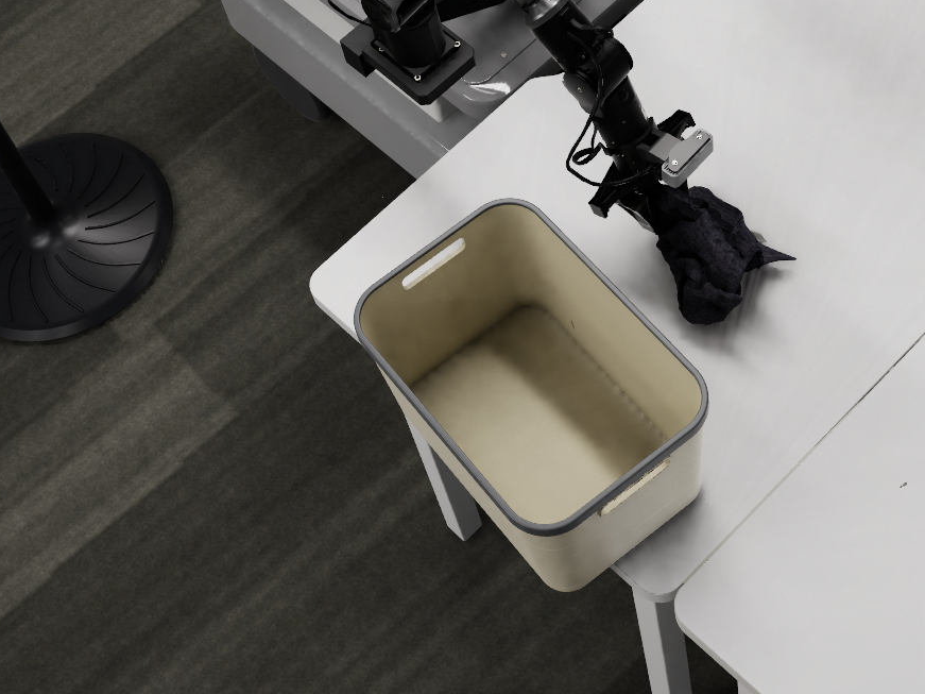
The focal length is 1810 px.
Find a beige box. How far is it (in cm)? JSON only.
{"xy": [534, 450], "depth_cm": 206.3}
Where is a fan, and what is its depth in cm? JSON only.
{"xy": [90, 204], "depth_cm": 325.8}
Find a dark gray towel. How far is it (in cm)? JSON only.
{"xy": [712, 230], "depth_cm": 206.6}
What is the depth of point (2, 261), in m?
3.228
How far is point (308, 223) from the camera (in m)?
3.199
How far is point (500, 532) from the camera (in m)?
2.810
